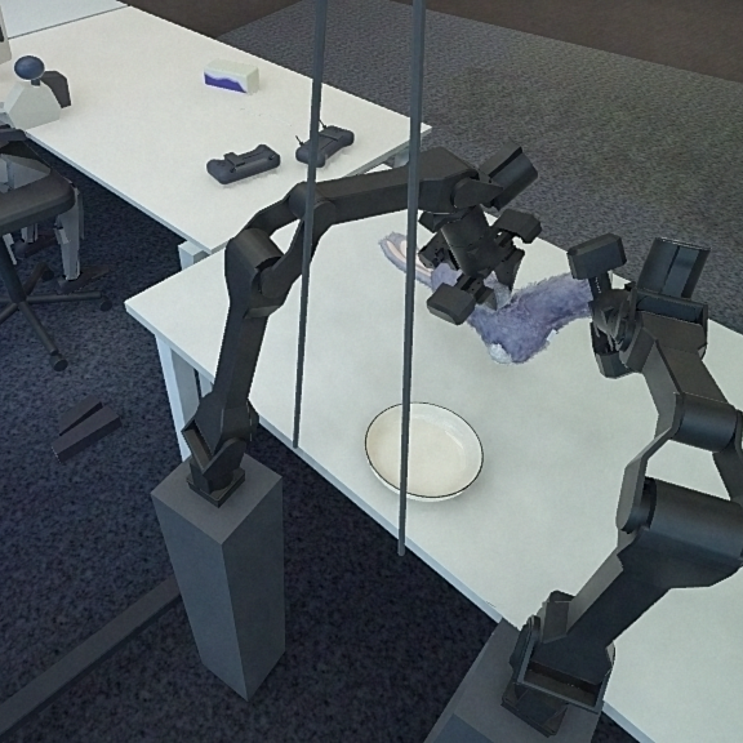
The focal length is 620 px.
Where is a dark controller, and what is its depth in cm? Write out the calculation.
Location: (261, 156)
Endpoints: (210, 174), (277, 152)
Span in pixels = sqrt((277 - 210)^2 + (174 - 152)^2) = 71 px
Actual span: about 17.7 cm
Distance from the camera = focal length * actual span / span in pixels = 620 * 17.7 / 71 = 154.6 cm
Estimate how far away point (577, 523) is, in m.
0.90
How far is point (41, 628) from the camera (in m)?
1.52
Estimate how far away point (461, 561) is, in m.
0.86
